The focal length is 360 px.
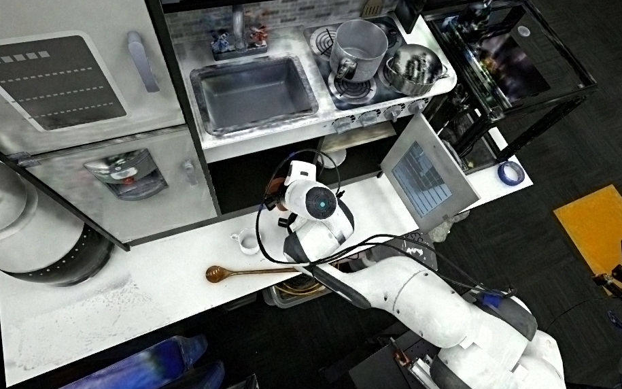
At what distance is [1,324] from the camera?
3.366 ft

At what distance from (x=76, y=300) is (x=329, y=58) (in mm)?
993

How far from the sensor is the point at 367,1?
0.891 m

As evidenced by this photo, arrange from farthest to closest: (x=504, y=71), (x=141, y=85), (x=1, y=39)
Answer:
(x=504, y=71)
(x=141, y=85)
(x=1, y=39)

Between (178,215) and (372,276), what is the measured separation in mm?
605

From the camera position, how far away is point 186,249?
3.829 feet

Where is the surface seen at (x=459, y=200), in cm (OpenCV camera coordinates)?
(40.6, 1.8, 97.0)

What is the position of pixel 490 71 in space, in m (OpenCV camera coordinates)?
(0.548, -0.376, 1.072)

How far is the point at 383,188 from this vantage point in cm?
134.4

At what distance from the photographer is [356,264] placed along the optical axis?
175.1cm

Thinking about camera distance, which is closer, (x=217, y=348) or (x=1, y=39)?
(x=1, y=39)

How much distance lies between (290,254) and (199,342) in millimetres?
788

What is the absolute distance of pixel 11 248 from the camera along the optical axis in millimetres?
805

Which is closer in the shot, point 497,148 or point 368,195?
point 368,195

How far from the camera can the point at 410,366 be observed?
1161 mm

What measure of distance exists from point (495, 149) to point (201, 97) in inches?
46.94

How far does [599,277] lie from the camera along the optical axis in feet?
3.236
